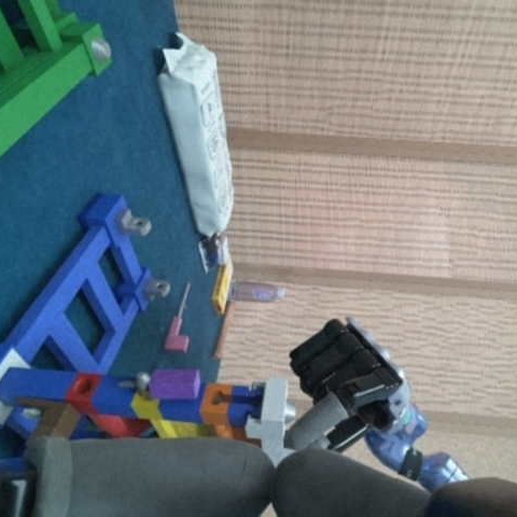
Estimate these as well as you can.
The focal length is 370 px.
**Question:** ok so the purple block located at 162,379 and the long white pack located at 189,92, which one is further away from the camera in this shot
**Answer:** The long white pack

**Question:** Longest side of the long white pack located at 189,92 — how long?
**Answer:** 352 millimetres

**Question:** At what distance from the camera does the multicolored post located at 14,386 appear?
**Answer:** 250 millimetres

